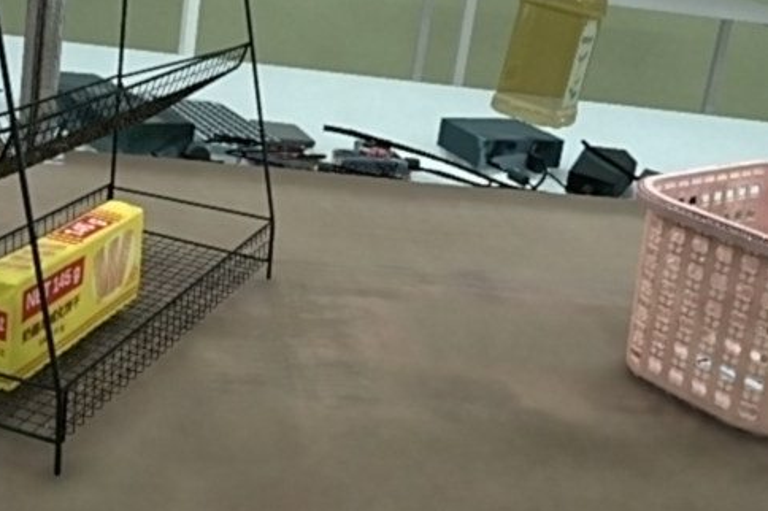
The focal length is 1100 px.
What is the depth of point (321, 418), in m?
0.833
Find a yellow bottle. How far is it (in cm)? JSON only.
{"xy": [540, 89], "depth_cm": 82.1}
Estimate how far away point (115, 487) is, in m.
0.711
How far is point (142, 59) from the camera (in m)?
2.053
